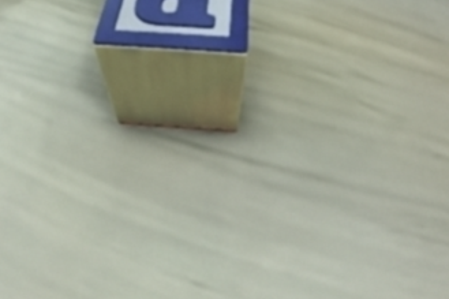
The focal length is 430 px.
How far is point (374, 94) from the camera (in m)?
0.113
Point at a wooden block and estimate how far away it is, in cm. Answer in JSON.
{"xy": [191, 14], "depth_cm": 8.3}
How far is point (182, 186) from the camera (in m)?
0.095
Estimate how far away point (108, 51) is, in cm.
7.9
